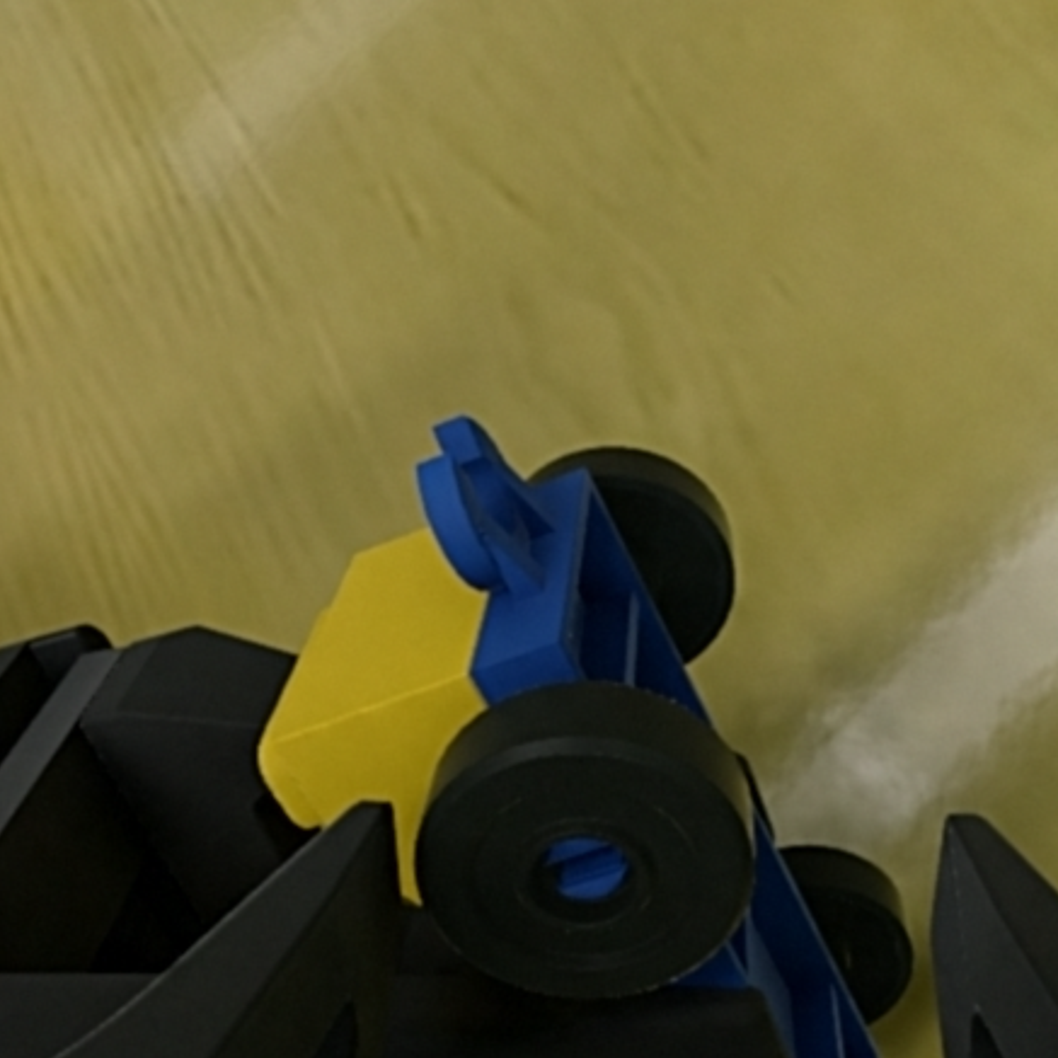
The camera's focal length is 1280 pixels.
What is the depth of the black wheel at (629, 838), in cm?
9.9
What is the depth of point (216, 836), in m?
0.16
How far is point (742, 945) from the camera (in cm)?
12.9
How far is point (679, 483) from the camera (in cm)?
13.9
